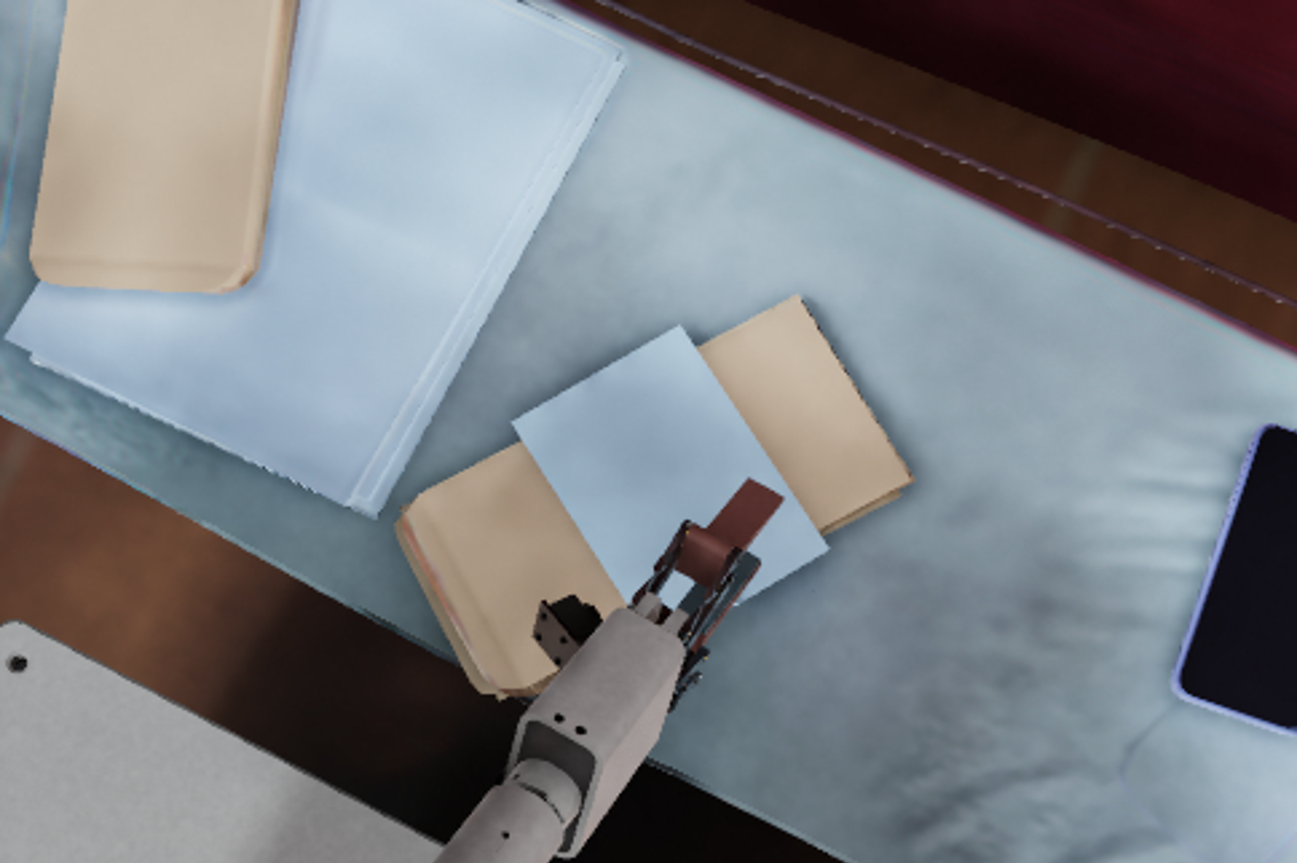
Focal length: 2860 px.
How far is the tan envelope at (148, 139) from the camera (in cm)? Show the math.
Actual size: about 12.1 cm
Edges: (48, 127), (265, 154)
Size in the image = sqrt((265 - 48)^2 + (154 - 127)^2) = 219 px
Depth = focal length * actual size / size in the image = 2860 * 12.1 / 219 = 158.0 cm
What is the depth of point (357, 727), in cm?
193.8
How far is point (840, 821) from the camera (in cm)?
147.8
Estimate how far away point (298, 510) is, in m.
1.526
